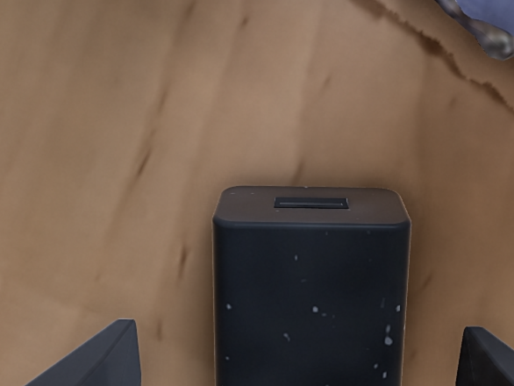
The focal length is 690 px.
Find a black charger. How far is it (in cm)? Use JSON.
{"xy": [315, 363], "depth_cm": 11.5}
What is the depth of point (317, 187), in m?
0.13
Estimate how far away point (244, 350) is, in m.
0.11
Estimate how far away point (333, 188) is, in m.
0.13
